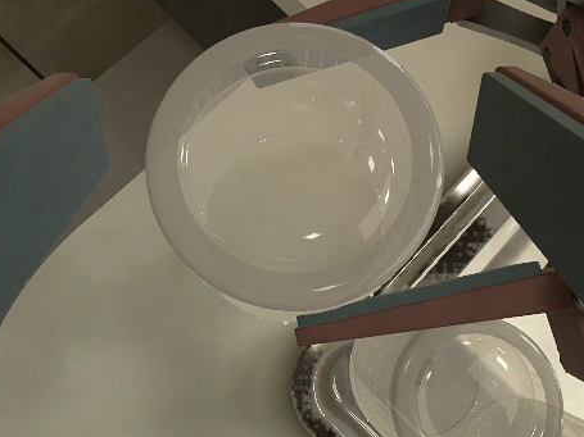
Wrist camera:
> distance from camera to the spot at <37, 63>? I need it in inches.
24.7 inches.
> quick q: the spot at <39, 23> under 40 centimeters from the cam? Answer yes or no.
No.
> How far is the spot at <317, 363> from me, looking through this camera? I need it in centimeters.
26.7 centimeters.
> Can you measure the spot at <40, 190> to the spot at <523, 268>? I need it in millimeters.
101 millimeters.
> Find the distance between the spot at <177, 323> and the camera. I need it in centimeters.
28.5 centimeters.
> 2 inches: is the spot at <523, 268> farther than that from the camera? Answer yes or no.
Yes.
